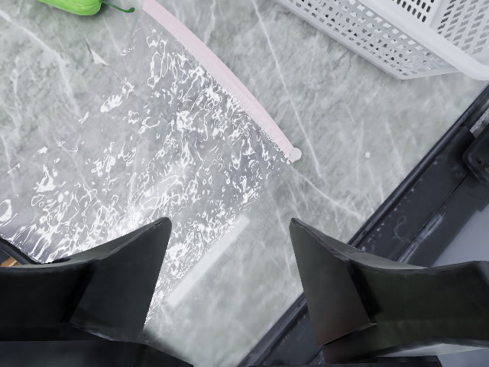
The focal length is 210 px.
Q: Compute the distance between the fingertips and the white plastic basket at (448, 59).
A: 26.7cm
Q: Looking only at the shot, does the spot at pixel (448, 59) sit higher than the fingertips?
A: yes
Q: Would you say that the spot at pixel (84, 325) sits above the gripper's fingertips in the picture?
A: no
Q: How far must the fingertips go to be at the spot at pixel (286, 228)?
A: 18.2cm
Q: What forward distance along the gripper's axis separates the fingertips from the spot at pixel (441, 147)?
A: 19.4cm
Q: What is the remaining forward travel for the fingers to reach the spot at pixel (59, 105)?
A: 16.3cm
